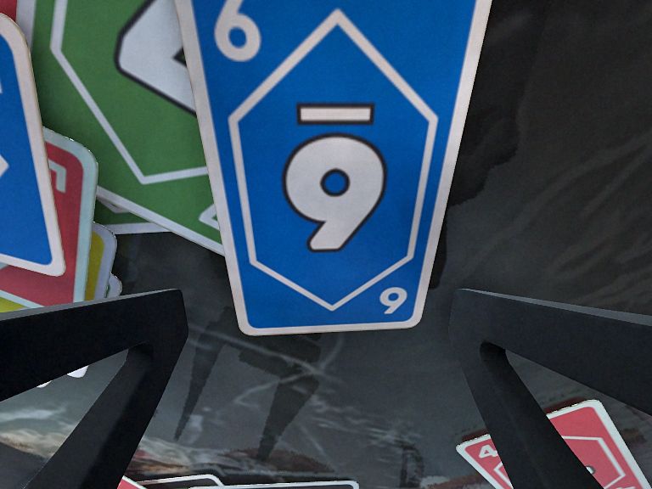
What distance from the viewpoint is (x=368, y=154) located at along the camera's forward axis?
6.1cm

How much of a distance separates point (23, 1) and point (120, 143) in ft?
0.086

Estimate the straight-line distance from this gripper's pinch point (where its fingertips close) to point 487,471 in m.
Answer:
0.121

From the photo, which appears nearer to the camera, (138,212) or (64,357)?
(64,357)

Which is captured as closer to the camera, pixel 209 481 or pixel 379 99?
pixel 379 99

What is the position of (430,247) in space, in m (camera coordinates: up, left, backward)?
(-0.001, -0.028, -0.073)

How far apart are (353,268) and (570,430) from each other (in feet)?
0.374

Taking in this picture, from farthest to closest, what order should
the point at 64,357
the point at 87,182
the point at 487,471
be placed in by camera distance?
the point at 487,471, the point at 87,182, the point at 64,357

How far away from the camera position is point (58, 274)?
71 mm

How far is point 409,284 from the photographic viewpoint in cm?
7.9

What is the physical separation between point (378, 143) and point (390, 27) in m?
0.020

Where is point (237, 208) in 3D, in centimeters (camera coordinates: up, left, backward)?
(0.9, 2.1, -6.5)

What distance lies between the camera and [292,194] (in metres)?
0.064

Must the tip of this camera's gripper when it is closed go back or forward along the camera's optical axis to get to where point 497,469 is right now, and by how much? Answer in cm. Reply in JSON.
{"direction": "forward", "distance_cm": 4.6}

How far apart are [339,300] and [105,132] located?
6.9 centimetres

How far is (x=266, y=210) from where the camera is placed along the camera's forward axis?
0.215 feet

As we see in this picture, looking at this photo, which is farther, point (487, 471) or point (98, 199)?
point (487, 471)

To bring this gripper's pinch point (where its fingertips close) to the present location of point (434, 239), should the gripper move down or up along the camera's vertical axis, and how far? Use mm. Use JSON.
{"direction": "up", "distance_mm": 19}

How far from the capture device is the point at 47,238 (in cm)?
6.6

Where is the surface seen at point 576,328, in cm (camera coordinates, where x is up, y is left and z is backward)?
(-1.2, -3.5, -3.8)

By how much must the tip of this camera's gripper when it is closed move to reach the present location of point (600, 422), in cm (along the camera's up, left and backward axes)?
(-4.9, -10.6, -2.9)

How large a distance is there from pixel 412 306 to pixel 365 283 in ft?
0.058

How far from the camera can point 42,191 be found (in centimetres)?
6.1

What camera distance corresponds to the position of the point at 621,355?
33 mm

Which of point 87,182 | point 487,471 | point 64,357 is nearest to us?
point 64,357

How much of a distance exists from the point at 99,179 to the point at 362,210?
0.062 m

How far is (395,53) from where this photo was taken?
0.171 feet
